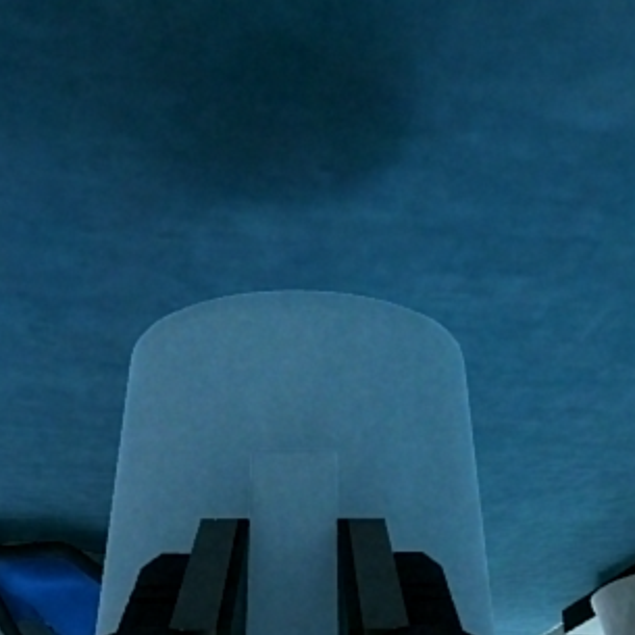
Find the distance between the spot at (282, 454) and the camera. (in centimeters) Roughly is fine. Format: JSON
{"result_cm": 16}
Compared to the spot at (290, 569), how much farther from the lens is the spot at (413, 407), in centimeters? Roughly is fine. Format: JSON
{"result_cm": 5}
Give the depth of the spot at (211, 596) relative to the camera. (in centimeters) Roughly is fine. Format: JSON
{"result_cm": 13}
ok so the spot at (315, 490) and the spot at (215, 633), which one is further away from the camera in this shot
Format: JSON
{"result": "spot at (315, 490)"}
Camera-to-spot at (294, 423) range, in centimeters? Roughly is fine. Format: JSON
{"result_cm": 19}
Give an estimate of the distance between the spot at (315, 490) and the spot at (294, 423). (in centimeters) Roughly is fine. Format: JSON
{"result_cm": 3}
